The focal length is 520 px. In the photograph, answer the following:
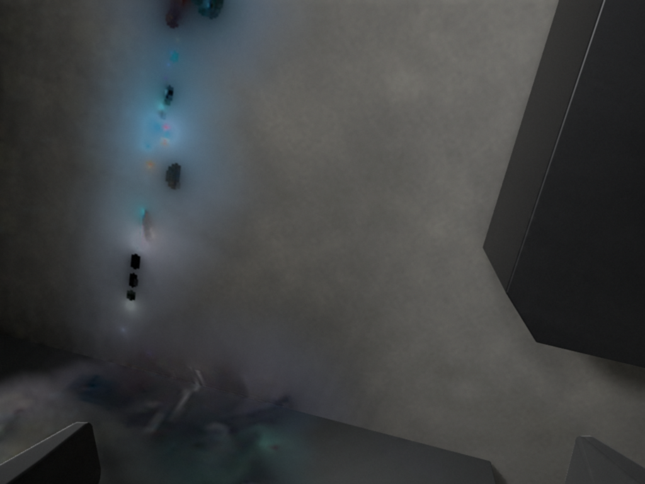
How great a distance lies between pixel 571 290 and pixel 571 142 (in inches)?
7.77

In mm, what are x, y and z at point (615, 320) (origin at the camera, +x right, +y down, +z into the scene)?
(395, 106, 700)

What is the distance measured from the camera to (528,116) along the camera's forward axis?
0.806 m

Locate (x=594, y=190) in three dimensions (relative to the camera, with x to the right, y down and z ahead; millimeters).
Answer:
(344, -65, 656)

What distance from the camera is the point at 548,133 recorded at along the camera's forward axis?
685 millimetres

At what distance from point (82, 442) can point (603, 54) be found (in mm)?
687

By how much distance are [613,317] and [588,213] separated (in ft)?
0.492

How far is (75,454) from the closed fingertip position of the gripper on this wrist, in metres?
0.048

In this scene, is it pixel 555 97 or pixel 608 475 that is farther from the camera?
pixel 555 97

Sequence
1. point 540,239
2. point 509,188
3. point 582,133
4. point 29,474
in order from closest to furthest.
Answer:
point 29,474
point 582,133
point 540,239
point 509,188

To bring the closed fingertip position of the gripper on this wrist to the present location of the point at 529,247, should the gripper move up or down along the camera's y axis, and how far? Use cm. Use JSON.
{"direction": "up", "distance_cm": 3.5}

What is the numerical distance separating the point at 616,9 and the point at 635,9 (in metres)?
0.021

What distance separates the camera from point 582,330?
2.331 feet

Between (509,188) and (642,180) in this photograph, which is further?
(509,188)

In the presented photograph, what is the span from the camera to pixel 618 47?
0.607m

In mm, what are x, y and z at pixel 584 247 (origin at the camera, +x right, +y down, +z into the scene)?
(342, 8, 679)

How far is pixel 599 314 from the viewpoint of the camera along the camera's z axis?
2.299 ft

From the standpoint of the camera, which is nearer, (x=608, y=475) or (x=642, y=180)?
(x=608, y=475)

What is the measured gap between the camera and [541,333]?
0.720 meters

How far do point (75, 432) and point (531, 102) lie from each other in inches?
33.09

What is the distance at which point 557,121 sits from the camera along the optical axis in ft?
2.166

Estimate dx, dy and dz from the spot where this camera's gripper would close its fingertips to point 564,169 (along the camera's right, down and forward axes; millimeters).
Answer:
(302, -134, 551)

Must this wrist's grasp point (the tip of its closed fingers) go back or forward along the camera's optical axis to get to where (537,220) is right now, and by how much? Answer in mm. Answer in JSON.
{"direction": "forward", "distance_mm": 573}

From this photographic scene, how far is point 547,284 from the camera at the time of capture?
27.53 inches

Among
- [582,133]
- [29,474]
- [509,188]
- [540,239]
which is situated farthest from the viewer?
[509,188]

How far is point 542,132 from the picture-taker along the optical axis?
2.333 ft
